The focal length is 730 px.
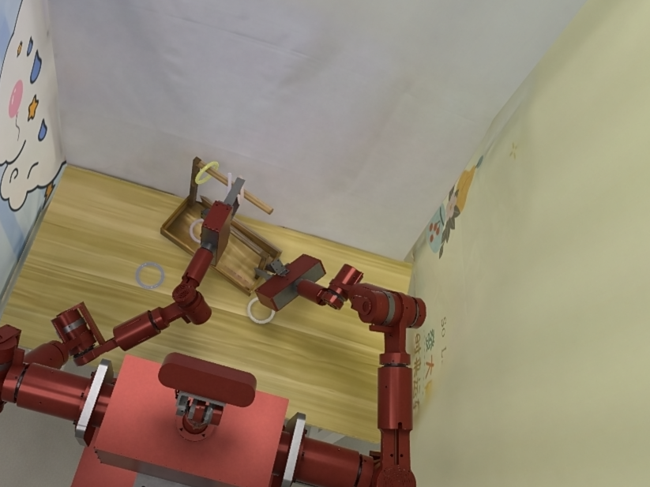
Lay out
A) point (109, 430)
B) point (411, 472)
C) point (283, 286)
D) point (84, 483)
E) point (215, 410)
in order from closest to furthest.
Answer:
point (215, 410), point (109, 430), point (411, 472), point (283, 286), point (84, 483)

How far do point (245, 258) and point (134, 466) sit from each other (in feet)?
2.395

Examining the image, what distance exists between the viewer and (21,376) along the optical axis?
128.7 centimetres

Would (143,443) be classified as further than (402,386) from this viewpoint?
No

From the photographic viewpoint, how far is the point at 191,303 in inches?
62.87

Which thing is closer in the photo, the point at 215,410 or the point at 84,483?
the point at 215,410

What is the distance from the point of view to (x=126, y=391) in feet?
4.124

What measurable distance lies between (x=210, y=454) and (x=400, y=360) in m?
0.382

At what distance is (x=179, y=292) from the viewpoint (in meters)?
1.591

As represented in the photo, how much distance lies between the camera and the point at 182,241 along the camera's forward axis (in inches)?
74.52

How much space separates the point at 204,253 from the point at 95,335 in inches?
11.84

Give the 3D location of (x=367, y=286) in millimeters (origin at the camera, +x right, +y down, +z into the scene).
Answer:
(90, 90, 1545)

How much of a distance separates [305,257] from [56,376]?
70.3cm

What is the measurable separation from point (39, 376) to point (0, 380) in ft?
0.223

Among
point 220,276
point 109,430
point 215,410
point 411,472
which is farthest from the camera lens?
point 220,276

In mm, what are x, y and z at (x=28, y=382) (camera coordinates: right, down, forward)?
(-523, 245, 1272)

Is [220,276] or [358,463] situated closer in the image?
[358,463]

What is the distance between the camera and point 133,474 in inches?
83.38

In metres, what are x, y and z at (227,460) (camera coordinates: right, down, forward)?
(-0.167, 0.374, 1.249)

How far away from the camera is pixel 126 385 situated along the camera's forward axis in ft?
4.136

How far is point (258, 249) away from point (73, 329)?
479 millimetres

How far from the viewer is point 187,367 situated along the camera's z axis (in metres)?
1.118

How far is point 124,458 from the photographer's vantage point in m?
1.242
